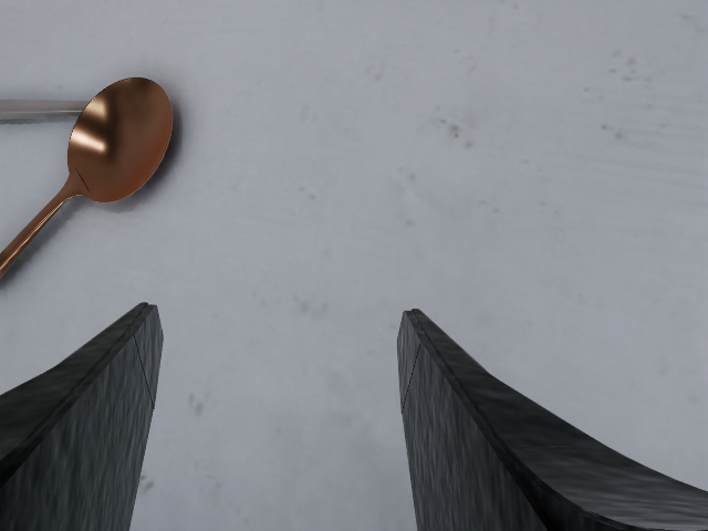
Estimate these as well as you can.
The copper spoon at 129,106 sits 31.6 cm from the camera.
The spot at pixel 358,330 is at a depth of 25.9 cm.
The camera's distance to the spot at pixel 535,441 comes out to 8.7 cm.
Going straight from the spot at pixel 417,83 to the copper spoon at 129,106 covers 11.8 cm.
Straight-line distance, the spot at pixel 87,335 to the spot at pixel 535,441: 25.1 cm.
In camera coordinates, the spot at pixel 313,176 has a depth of 27.9 cm.
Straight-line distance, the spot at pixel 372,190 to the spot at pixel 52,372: 17.4 cm.
